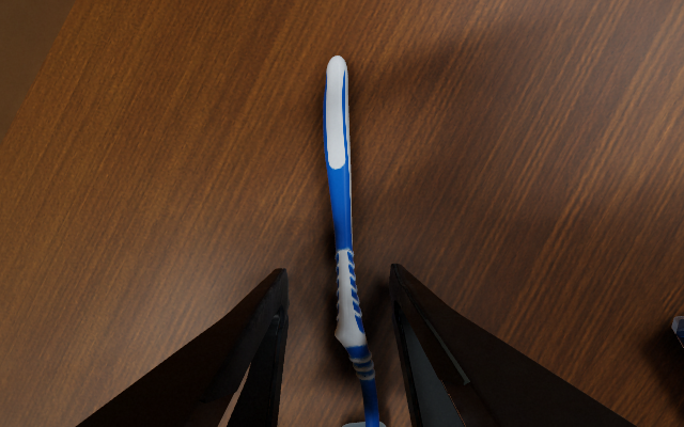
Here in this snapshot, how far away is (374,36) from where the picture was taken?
0.11 meters

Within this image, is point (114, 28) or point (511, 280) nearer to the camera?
point (511, 280)

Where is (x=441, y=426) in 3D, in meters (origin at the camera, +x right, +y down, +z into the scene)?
(0.028, 0.059, 0.070)

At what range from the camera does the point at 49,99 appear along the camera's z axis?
12.7cm

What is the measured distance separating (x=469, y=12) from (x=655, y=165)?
9.3cm

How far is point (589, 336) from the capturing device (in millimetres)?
98

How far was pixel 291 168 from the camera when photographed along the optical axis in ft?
0.37

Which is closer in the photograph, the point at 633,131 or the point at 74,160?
the point at 633,131

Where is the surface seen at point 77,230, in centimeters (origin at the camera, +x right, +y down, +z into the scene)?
(-12.9, 0.8, 12.4)

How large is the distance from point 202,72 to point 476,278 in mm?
151

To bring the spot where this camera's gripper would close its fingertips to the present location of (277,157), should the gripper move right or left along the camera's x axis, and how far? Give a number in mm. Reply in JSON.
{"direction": "left", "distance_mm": 27}

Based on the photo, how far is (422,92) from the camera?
0.349ft

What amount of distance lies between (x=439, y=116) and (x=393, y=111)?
1.9 centimetres

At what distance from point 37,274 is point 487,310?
0.21m

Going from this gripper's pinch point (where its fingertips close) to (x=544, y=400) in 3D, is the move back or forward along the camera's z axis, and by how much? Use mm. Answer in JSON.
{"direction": "back", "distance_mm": 65}

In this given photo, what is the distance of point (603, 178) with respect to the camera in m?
0.10

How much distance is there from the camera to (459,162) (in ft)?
0.34

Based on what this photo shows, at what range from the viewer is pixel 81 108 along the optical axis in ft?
0.41

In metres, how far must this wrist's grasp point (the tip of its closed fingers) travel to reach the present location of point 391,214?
0.04

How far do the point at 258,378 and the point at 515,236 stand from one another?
10.6cm

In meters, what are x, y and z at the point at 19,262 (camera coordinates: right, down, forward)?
(-0.162, 0.024, 0.127)

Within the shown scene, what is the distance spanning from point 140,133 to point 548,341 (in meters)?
0.20

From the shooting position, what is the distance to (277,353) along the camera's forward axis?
83 mm

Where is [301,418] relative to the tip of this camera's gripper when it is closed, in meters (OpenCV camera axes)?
(-0.016, 0.063, 0.008)
